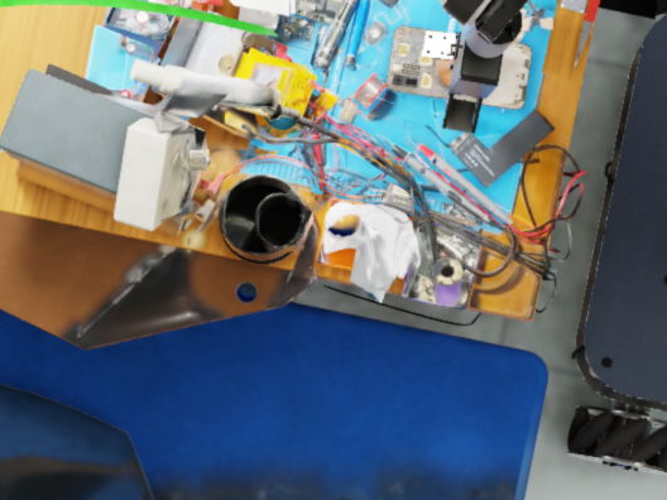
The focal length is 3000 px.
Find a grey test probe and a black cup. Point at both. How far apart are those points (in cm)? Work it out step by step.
Grey test probe: pixel (418, 166), depth: about 324.1 cm
Black cup: pixel (246, 214), depth: about 324.1 cm
Difference across the image: about 19.2 cm
Depth difference = 324.1 - 324.1 = 0.0 cm
Distance = sqrt(difference across the image^2 + depth difference^2) = sqrt(19.2^2 + 0.0^2) = 19.2 cm
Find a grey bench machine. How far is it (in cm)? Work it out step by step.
Pixel: (111, 138)
Edges: (132, 225), (159, 65)
Apparent size = sqrt((159 - 132)^2 + (225 - 65)^2) = 162 px
Physical size: about 16.3 cm
Distance = focal length * physical size / apparent size = 3000 * 16.3 / 162 = 301.9 cm
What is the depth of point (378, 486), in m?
3.47
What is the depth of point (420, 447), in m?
3.47
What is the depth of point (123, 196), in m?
3.02
